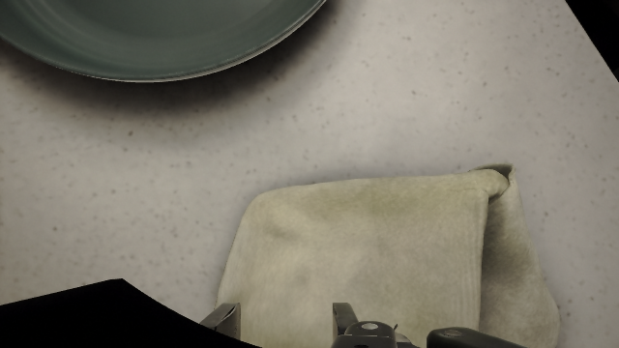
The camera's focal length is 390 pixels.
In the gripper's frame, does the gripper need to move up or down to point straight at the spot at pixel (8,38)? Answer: up
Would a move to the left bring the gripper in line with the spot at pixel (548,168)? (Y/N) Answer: N
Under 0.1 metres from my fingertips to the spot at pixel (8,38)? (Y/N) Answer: N
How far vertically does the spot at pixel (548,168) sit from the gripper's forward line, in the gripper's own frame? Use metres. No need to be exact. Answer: up: 0.07 metres
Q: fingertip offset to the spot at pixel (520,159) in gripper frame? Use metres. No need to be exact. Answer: right: 0.13 metres, up: 0.07 metres, forward: 0.08 metres
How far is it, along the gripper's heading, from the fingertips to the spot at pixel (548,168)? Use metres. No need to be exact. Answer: around 0.08 metres
